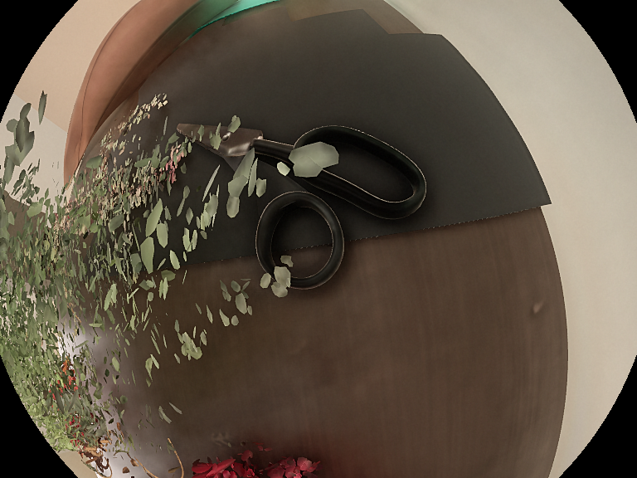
**Point [431, 70] closer than 20 cm to the lens? (Y/N)**
Y

**Calculate the distance from the green curved band at [235, 7] to the green foliage at [114, 225]. [centimetres]**
42.0

**Please report the distance between the lens and the green foliage at [114, 225]. [centimetres]**
5.7

**Give the 3D distance separating point [453, 331] and the pinkish brown folded sheet at [125, 57]. [centimetres]**
43.5

**Can you estimate how far point [277, 213] is from the curved red flower at [201, 470] in centimetres?**
12.9

